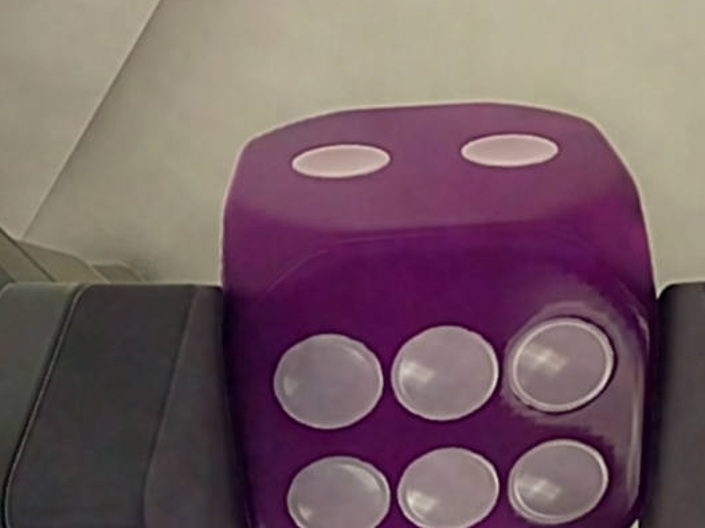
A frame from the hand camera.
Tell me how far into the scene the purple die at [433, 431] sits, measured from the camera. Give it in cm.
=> 8.6 centimetres
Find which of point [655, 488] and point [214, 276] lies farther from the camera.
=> Point [214, 276]
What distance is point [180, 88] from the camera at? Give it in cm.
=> 24.1 centimetres
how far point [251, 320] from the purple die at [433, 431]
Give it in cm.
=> 1.8 centimetres
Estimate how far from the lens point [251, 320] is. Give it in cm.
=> 8.1 centimetres
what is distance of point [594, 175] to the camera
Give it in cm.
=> 8.6 centimetres
